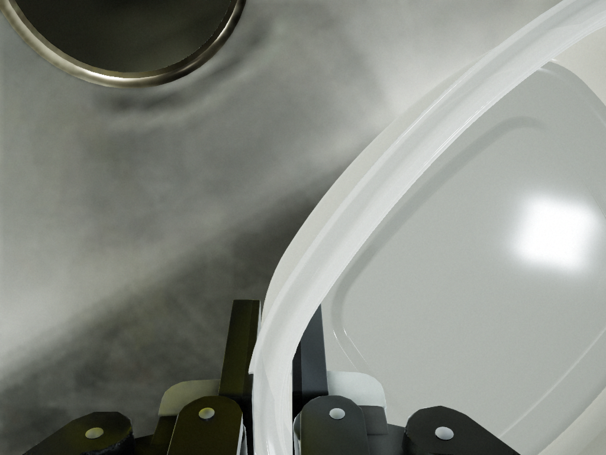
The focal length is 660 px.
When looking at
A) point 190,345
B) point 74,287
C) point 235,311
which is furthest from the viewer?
point 190,345

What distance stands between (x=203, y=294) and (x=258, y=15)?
107mm

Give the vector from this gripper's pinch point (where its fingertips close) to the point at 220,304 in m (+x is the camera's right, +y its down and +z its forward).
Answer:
(-0.027, 0.004, 0.095)

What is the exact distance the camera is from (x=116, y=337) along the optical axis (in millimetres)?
249

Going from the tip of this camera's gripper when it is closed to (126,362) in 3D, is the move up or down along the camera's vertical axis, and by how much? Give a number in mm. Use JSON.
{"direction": "down", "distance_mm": 26}

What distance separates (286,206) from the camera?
0.260 meters

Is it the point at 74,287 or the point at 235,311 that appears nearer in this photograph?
the point at 235,311

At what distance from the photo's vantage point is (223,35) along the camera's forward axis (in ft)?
0.767

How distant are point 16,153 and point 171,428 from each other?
0.135 metres

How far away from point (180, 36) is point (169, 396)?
0.139m

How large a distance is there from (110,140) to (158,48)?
3.6cm

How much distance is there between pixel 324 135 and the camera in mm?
258

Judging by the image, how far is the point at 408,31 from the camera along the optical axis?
26.0cm

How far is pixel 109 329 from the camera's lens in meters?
0.248

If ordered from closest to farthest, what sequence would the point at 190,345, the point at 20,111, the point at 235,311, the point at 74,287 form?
1. the point at 235,311
2. the point at 20,111
3. the point at 74,287
4. the point at 190,345

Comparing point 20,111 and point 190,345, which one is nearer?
point 20,111

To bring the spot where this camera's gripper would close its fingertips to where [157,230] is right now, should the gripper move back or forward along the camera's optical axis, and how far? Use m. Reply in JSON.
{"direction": "forward", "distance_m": 0.079}

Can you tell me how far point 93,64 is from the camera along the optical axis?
8.72 inches

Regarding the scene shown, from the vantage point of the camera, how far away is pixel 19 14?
8.26 inches

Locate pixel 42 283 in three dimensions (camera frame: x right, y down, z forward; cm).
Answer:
(-9.3, 2.0, 23.5)

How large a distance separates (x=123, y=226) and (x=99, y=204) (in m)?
0.012

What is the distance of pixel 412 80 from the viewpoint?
26.6cm

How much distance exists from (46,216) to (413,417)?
0.529 ft

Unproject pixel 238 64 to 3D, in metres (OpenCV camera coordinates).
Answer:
(-0.024, -0.060, 0.240)

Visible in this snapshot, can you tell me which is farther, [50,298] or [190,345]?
[190,345]

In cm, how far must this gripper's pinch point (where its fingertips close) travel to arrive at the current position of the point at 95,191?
10.4

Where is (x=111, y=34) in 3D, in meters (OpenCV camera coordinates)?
(-0.065, -0.065, 0.221)
